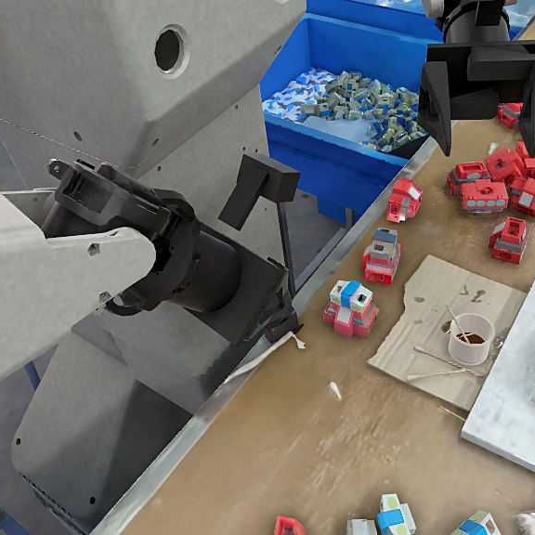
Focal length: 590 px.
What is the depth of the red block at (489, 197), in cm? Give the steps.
Real span ≈ 5.2 cm
Edges: (460, 197), (507, 197)
Apparent span = 507 − 460 = 47 px
Distance from the camera = focal length × real span / apparent span = 590 × 5.2 / 47 = 65.3 cm
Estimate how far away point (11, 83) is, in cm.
43.6
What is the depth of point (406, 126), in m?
1.222
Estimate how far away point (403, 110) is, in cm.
122.8
